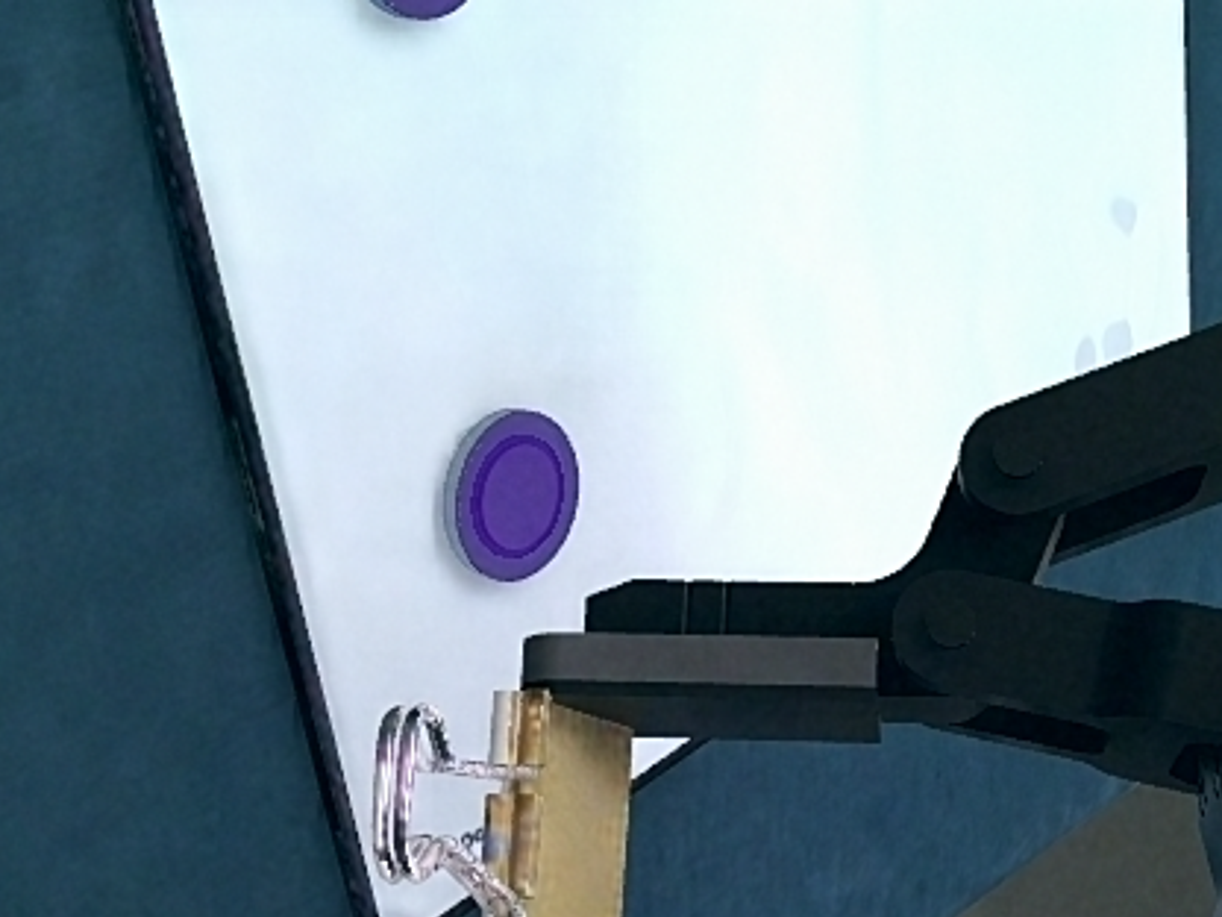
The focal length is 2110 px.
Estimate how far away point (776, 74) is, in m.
0.410
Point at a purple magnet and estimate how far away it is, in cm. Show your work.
Pixel: (521, 474)
Edge pixels: (511, 409), (511, 581)
Apparent span = 581 - 409 = 172 px
True span ~ 3.1 cm
Distance from the camera = focal length * true span / apparent span = 2110 * 3.1 / 172 = 38.0 cm
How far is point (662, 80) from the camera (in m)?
0.386
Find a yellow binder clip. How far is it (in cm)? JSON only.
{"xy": [565, 780], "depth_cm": 22.3}
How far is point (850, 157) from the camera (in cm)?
43.3
